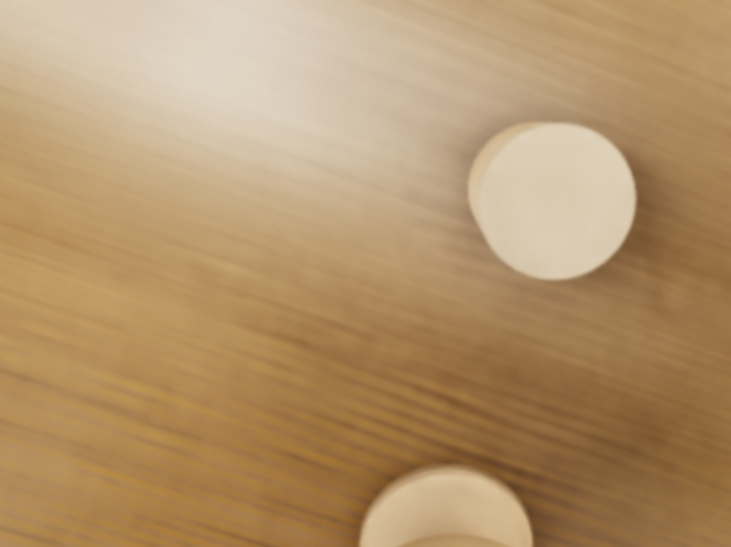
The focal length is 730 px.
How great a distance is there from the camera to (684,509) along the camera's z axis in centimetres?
17.1

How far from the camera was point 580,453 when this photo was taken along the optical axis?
170mm

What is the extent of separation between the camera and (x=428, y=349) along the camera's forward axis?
6.59 inches

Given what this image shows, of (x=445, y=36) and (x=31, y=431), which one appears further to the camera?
(x=31, y=431)

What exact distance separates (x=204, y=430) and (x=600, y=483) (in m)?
0.095

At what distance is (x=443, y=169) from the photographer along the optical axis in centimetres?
15.9

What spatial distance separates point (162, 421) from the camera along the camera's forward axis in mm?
176

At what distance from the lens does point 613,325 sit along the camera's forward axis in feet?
0.534

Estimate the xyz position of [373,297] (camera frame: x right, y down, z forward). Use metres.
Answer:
(0.002, 0.005, 0.166)

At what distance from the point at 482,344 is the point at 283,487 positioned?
0.059m

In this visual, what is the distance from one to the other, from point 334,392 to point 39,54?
0.095 meters

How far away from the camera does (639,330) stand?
0.162 m

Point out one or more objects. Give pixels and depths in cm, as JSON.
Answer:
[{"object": "light wooden cylinder", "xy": [570, 175], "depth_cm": 12.7}]

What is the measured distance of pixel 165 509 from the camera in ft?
0.593

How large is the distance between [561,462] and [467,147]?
0.257ft

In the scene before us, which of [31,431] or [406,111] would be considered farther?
[31,431]

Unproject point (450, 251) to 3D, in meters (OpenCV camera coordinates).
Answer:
(0.019, -0.005, 0.162)
